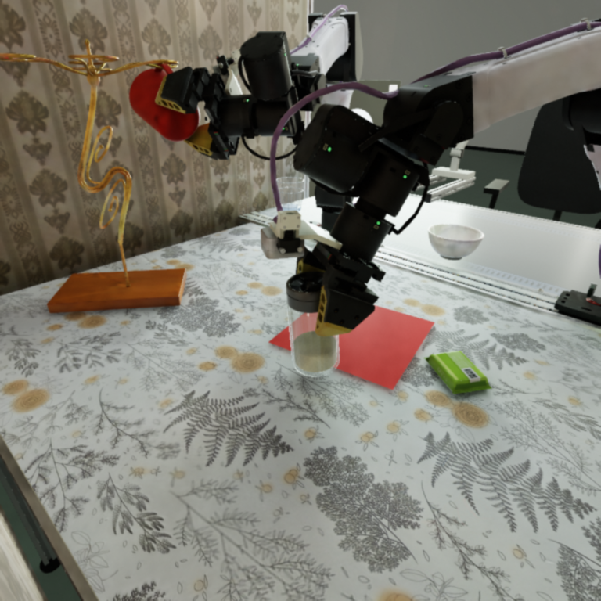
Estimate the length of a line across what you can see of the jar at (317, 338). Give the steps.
True size ~ 5.9 cm
Edges: (290, 341), (338, 336)
Size in pixels = sqrt((338 - 290)**2 + (341 - 336)**2) = 48 px
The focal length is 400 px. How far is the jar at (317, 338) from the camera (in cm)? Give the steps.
Distance = focal length * true size / size in pixels = 400 * 5.9 / 48 = 49.2 cm
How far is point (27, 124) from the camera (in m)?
0.728
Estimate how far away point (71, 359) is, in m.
0.559
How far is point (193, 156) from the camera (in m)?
1.003
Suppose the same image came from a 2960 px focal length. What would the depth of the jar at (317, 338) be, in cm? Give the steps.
Distance = focal length * true size / size in pixels = 2960 * 5.9 / 48 = 363.8 cm
